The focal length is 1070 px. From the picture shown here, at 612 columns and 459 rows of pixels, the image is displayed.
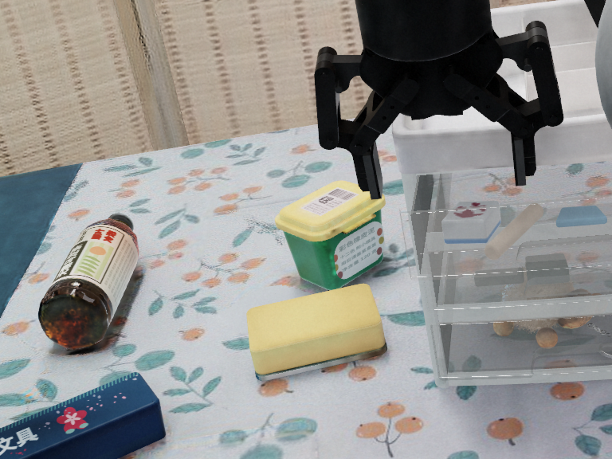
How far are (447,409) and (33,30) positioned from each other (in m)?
0.971

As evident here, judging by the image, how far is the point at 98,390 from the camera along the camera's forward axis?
85.6 cm

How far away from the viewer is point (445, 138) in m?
0.727

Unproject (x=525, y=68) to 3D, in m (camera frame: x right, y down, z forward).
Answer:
(0.127, -0.093, 0.618)

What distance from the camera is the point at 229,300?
1.019m

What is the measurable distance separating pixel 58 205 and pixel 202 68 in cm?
39.5

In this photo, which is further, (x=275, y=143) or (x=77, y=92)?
(x=77, y=92)

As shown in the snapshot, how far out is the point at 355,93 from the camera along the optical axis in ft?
5.215

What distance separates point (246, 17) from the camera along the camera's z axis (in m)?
1.558

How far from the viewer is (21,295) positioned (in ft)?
3.640

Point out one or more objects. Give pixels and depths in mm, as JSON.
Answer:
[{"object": "yellow sponge", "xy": [328, 327], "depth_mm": 882}, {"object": "brown bottle", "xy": [88, 303], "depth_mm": 958}, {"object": "dark blue pencil case", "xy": [147, 427], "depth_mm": 831}]

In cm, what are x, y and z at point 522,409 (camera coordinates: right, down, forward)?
(16.0, 13.3, 79.1)

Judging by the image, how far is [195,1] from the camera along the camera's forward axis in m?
1.558

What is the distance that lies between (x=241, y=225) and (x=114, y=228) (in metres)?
0.152

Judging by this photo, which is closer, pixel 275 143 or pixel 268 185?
pixel 268 185

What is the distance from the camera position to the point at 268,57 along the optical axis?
158.3cm

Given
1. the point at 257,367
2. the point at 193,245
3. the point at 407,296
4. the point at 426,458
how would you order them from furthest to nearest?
the point at 193,245
the point at 407,296
the point at 257,367
the point at 426,458

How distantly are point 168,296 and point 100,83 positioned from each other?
642 millimetres
